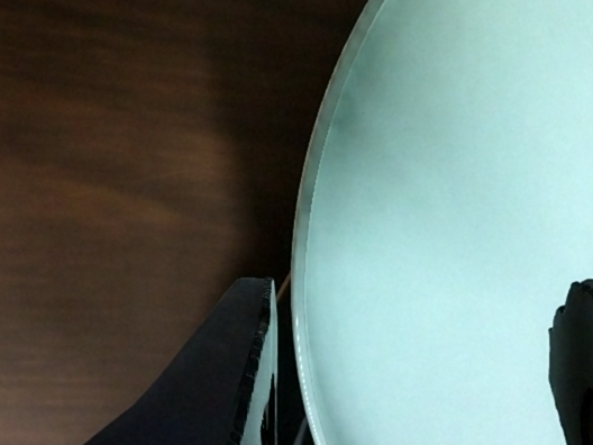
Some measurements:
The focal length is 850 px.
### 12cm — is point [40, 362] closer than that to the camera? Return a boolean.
False

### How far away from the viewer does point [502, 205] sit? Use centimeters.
Roughly 17.8cm.

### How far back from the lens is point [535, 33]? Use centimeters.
Roughly 17.4cm.

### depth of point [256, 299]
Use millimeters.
Roughly 88mm.

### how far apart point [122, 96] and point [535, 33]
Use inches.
Roughly 3.4in.

